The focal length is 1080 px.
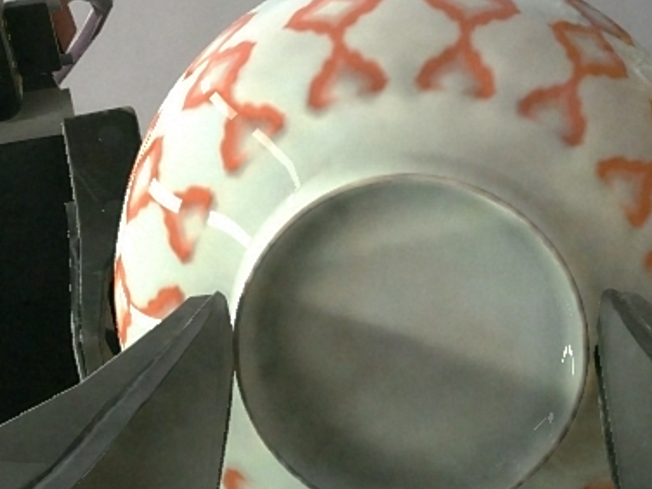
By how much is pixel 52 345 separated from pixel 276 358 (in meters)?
0.166

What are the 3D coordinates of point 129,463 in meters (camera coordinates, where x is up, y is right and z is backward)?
(-0.020, -0.018, -0.101)

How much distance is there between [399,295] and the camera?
0.502 ft

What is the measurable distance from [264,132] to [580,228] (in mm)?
48

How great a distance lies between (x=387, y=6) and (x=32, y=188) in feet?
0.603

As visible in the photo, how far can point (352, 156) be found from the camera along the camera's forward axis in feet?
0.507

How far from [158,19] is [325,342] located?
1.926ft

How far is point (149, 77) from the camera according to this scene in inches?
28.18

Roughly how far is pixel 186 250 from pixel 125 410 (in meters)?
0.063

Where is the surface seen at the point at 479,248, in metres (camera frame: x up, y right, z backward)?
(-0.001, 0.022, -0.151)

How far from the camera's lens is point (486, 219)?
150 millimetres

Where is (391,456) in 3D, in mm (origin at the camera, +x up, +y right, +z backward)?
(-31, 10, -157)

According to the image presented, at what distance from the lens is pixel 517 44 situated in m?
0.161

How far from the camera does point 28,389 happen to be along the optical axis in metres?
0.302

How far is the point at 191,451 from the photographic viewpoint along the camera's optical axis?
12.6cm

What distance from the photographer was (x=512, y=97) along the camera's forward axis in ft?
0.512

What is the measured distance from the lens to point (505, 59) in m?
0.159
